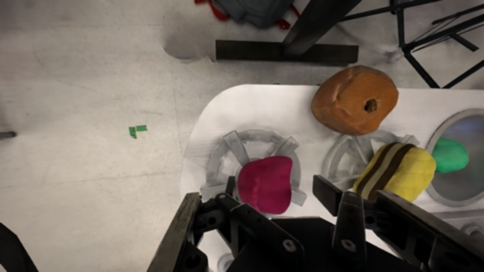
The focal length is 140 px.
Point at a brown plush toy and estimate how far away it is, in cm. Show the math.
Position in the image: (353, 111)
Edges: (328, 78), (381, 120)
Span in the image = √((381 − 328)² + (120 − 78)²) = 68 px
Real span ≈ 7.3 cm
Distance from the camera = focal length × real span / span in the image = 140 × 7.3 / 68 = 15.0 cm
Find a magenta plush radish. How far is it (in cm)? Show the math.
Position in the image: (266, 182)
Edges: (263, 212), (265, 157)
Span in the image = √((265 − 263)² + (212 − 157)²) = 55 px
Real span ≈ 5.8 cm
Distance from the camera = focal length × real span / span in the image = 140 × 5.8 / 55 = 14.8 cm
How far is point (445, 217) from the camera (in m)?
0.231
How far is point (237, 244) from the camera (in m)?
0.086
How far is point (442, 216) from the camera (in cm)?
23.3
